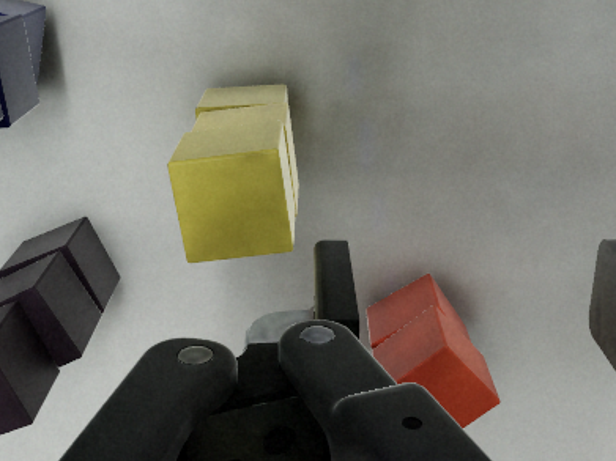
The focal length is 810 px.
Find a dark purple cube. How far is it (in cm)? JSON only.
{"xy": [59, 326], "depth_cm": 22.9}
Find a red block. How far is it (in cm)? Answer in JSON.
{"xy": [378, 323], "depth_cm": 26.5}
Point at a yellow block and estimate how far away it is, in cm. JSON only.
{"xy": [278, 95], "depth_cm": 23.7}
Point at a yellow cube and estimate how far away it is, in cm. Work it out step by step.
Location: (219, 165)
Edges: (175, 200), (291, 185)
Span in pixels = √((291 − 175)² + (200 − 185)²) = 117 px
Physical span ≈ 2.8 cm
Depth = focal length × physical span / span in pixels = 810 × 2.8 / 117 = 19.4 cm
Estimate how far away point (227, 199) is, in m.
0.184
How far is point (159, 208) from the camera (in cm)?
27.0
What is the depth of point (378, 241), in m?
0.271
